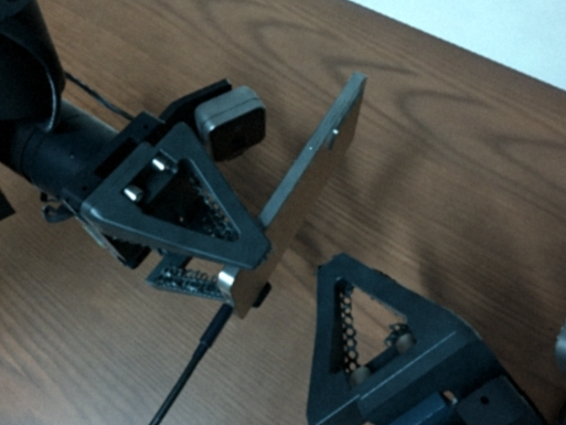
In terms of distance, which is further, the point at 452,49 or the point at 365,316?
the point at 452,49

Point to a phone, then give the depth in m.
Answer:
(238, 287), 0.234 m

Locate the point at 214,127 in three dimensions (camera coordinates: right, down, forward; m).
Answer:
(-0.041, -0.051, 0.266)

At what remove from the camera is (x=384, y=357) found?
0.165 metres

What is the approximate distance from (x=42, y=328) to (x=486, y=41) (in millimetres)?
535

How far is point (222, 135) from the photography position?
0.276 m

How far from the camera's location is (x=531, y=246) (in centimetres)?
40.3

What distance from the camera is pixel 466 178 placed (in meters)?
0.437

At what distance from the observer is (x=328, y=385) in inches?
6.46

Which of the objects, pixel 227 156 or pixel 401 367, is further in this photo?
pixel 227 156

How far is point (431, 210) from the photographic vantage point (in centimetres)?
42.3

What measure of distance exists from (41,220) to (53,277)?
6.3 centimetres

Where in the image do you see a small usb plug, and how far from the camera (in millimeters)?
[209, 338], 238 millimeters

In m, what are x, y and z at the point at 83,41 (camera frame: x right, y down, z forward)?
(-0.245, -0.211, 0.544)

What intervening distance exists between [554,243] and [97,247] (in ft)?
1.390

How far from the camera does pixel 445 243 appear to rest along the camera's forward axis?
0.408 meters

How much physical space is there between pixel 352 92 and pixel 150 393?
0.282 metres

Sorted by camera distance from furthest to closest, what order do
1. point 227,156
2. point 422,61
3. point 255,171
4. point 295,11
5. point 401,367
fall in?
point 295,11, point 422,61, point 255,171, point 227,156, point 401,367

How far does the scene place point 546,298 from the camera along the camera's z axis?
382 mm
